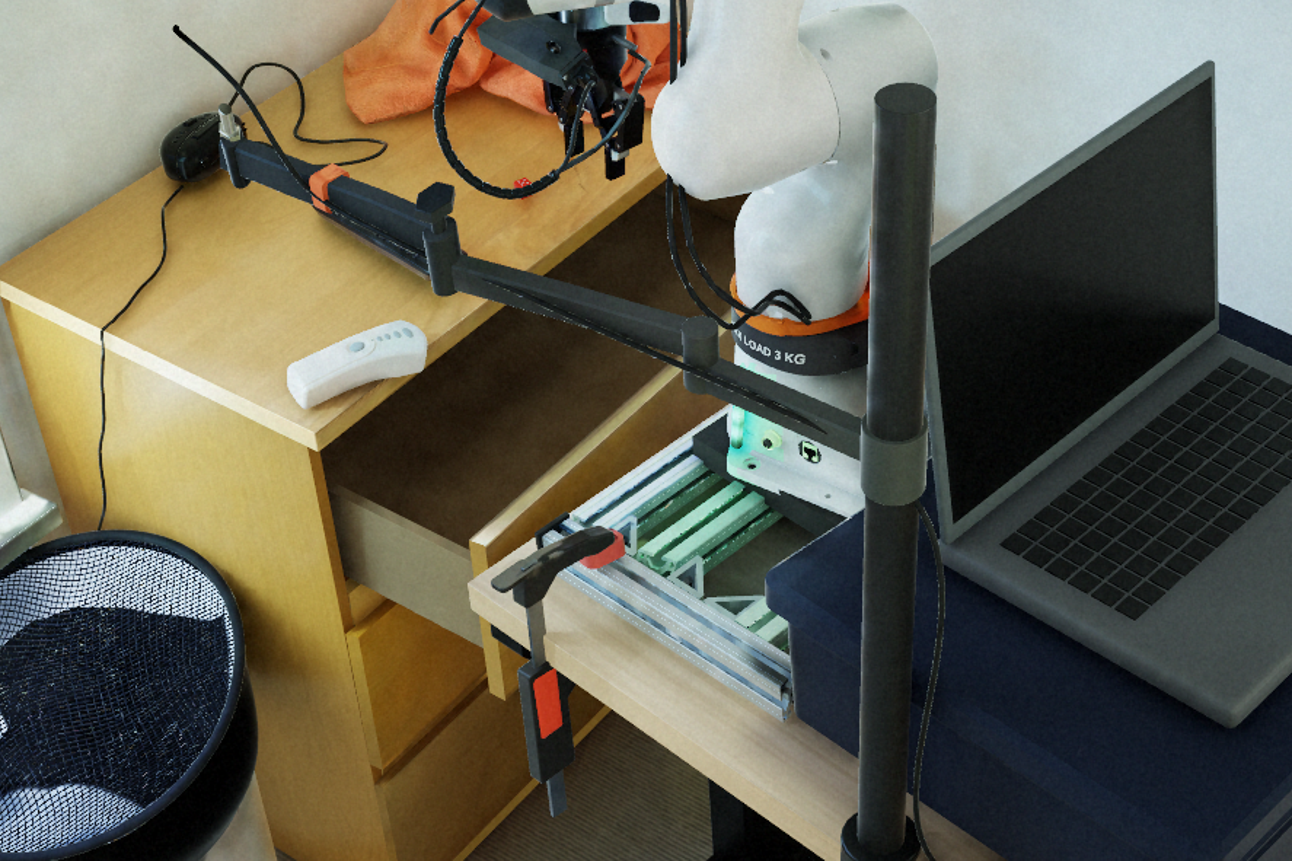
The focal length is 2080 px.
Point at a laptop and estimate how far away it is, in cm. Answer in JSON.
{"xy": [1100, 378], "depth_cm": 159.1}
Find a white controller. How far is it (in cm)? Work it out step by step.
Pixel: (395, 346)
Endpoints: (287, 385), (426, 340)
Size in pixels = √((426 - 287)² + (385 - 340)²) = 146 px
Actual size ≈ 13.9 cm
Distance from the camera = focal length · actual size / size in pixels = 2080 · 13.9 / 146 = 198.0 cm
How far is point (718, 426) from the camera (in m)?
1.86
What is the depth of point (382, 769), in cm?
227.3
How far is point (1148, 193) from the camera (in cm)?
156.0
